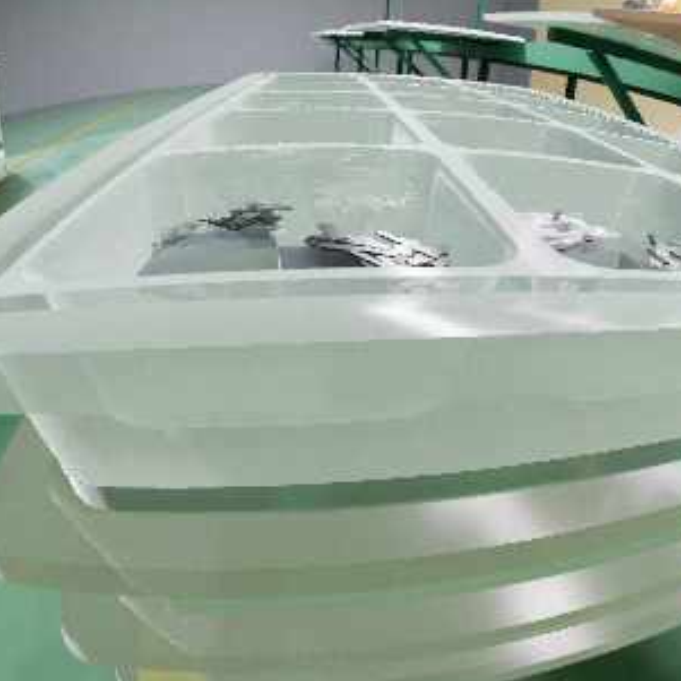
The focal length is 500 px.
Of the point at <677, 100> and the point at <290, 605>, the one nearer the lens is the point at <290, 605>.
A straight line from the point at <677, 100> to the point at <569, 673> would be 137.1 centimeters long.
The estimated depth of the point at <569, 673> from the camera is 49.5 centimeters.
The point at <415, 596> is at a depth of 15.0 centimeters.
The camera sees the point at <544, 675> at a depth of 49.8 centimeters.
The scene depth at the point at <591, 44> is 74.5 centimeters.
